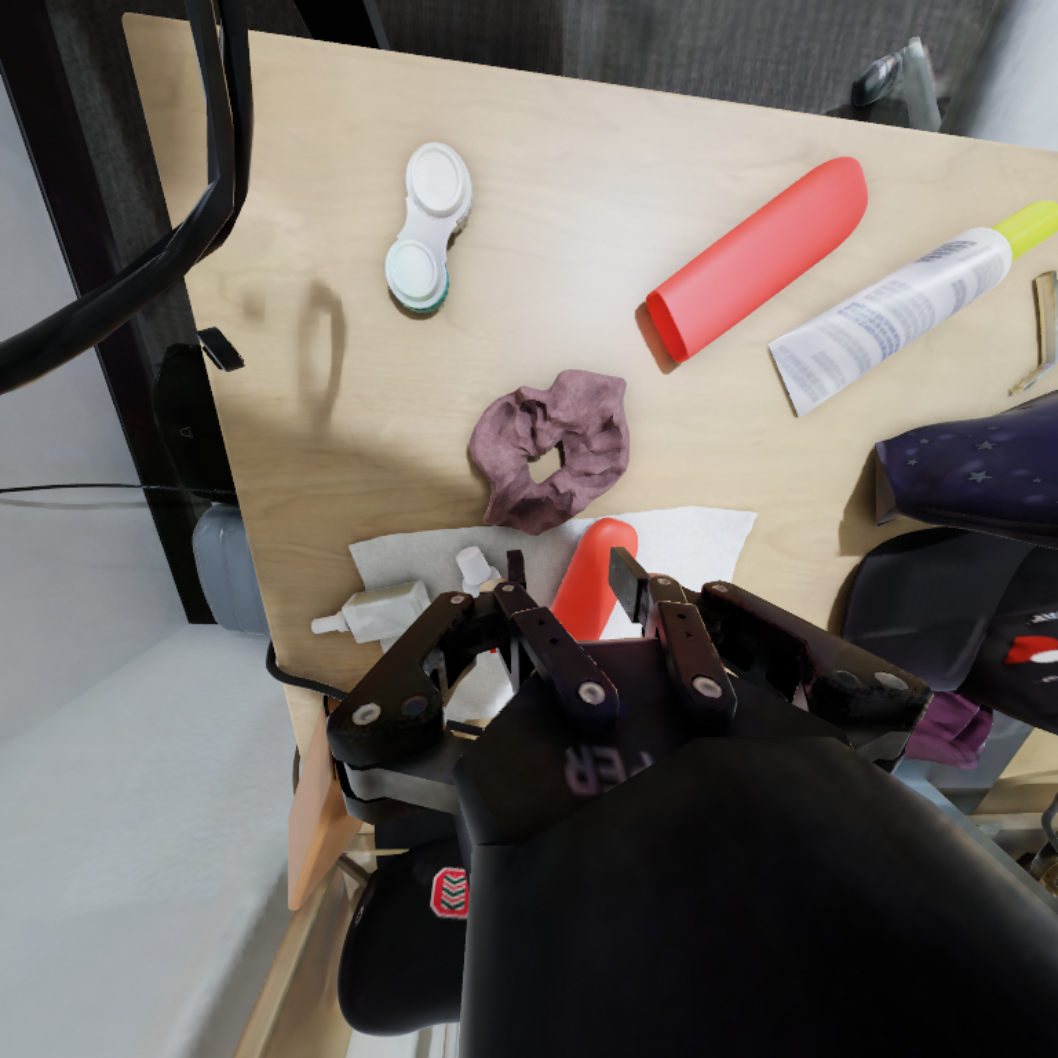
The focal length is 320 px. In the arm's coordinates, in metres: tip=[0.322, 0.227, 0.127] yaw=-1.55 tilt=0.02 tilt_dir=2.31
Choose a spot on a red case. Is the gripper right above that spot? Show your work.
Red case: at (792, 227)
Where the gripper would land: (550, 528)
Error right in the image ≈ 0.115 m
Error up in the image ≈ 0.162 m
Image right, in the arm's axes = (cos(yaw), sin(yaw)) = (cos(-1.55), sin(-1.55)) = (0.021, -1.000)
Image up, in the arm's axes = (-sin(yaw), cos(yaw)) = (1.000, 0.021)
Move = error right × image right + error up × image up = 0.115 × (0.021, -1.000) + 0.162 × (1.000, 0.021) = (0.164, -0.112) m
New position = tip + move = (0.322, 0.227) + (0.164, -0.112) = (0.486, 0.115) m
Length of the move = √(0.164² + (-0.112)²) = 0.199 m
Lined up (within 0.02 m)? 0.199 ≥ 0.02, so no
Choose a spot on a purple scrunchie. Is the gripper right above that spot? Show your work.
Purple scrunchie: at (544, 416)
Where the gripper would land: (550, 528)
Error right in the image ≈ -0.007 m
Error up in the image ≈ 0.073 m
Image right, in the arm's axes = (cos(yaw), sin(yaw)) = (cos(-1.55), sin(-1.55)) = (0.021, -1.000)
Image up, in the arm's axes = (-sin(yaw), cos(yaw)) = (1.000, 0.021)
Move = error right × image right + error up × image up = -0.007 × (0.021, -1.000) + 0.073 × (1.000, 0.021) = (0.073, 0.009) m
New position = tip + move = (0.322, 0.227) + (0.073, 0.009) = (0.395, 0.236) m
Length of the move = √(0.073² + 0.009²) = 0.074 m
Lined up (within 0.02 m)? 0.074 ≥ 0.02, so no
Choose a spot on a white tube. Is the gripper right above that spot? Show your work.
White tube: at (967, 273)
Where the gripper would land: (550, 528)
Error right in the image ≈ 0.207 m
Error up in the image ≈ 0.142 m
Image right, in the arm's axes = (cos(yaw), sin(yaw)) = (cos(-1.55), sin(-1.55)) = (0.021, -1.000)
Image up, in the arm's axes = (-sin(yaw), cos(yaw)) = (1.000, 0.021)
Move = error right × image right + error up × image up = 0.207 × (0.021, -1.000) + 0.142 × (1.000, 0.021) = (0.146, -0.204) m
New position = tip + move = (0.322, 0.227) + (0.146, -0.204) = (0.468, 0.023) m
Length of the move = √(0.146² + (-0.204)²) = 0.251 m
Lined up (within 0.02 m)? 0.251 ≥ 0.02, so no
